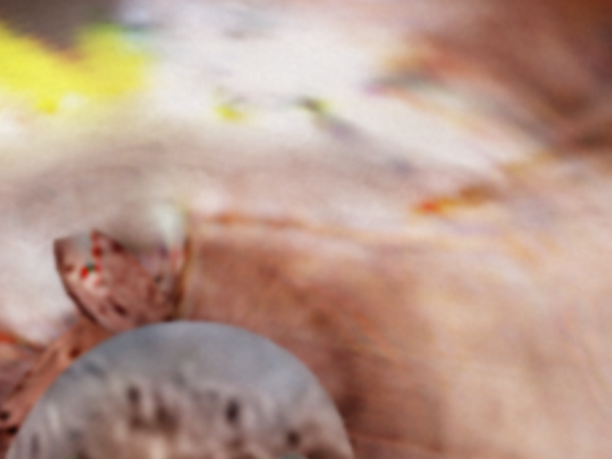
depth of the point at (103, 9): 7.1 cm
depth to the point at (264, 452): 11.0 cm
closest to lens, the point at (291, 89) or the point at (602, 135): The point at (602, 135)
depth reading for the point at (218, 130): 11.6 cm
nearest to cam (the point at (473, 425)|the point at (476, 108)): The point at (476, 108)
